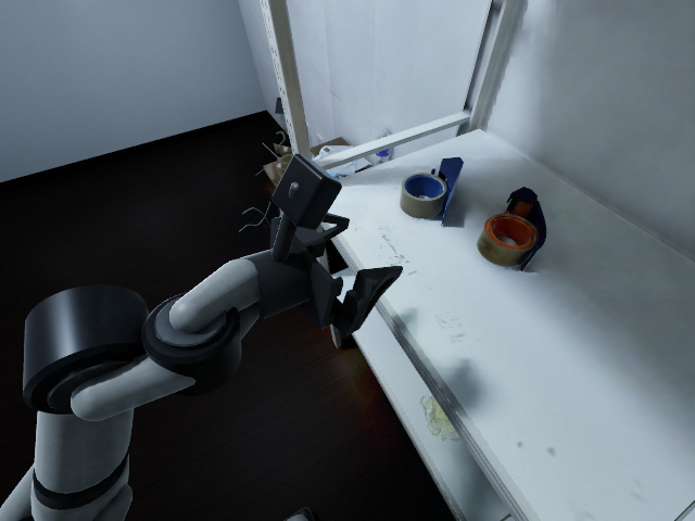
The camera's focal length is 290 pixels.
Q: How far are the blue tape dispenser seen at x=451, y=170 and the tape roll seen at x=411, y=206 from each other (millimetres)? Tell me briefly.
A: Approximately 111 millimetres.
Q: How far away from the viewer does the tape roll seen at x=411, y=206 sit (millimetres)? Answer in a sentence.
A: Its depth is about 575 millimetres.
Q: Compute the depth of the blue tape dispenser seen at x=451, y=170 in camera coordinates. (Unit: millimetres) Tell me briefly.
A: 586 millimetres from the camera.
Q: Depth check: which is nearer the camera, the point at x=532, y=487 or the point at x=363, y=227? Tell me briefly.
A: Looks like the point at x=532, y=487.
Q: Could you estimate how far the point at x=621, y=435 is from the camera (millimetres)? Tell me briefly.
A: Looks like 355 millimetres.
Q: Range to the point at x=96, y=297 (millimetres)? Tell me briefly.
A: Roughly 185 millimetres from the viewpoint.
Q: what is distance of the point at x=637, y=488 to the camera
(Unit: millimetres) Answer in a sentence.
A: I'd say 324 millimetres.
